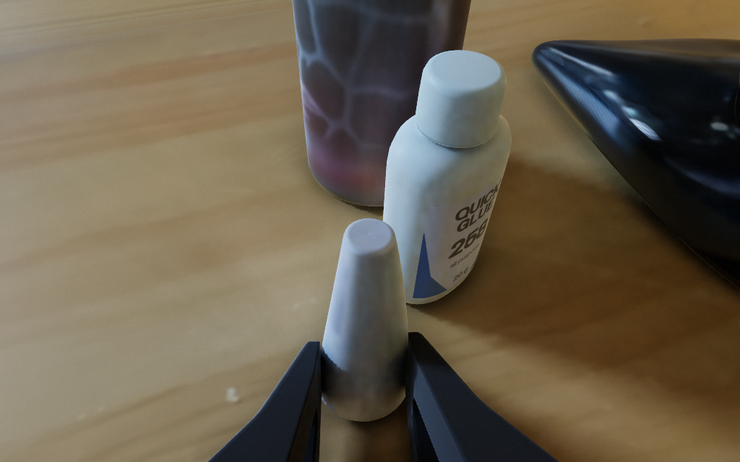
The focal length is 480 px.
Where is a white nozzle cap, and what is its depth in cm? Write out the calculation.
Pixel: (353, 347)
Opposite edges: (327, 317), (407, 322)
Size in the image = √((407 − 327)² + (322 − 317)²) = 80 px
Real size ≈ 1.6 cm
Depth = focal length × real size ÷ size in the image = 480 × 1.6 ÷ 80 = 9.6 cm
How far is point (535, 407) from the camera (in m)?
0.12
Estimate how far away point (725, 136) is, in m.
0.14
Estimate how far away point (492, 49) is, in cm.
23.7
